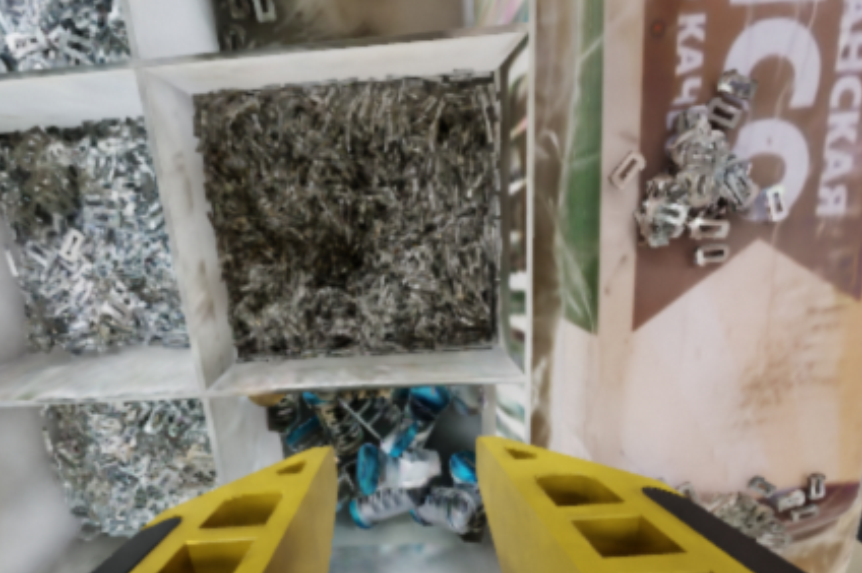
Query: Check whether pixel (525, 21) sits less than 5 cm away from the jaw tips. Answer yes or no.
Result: No
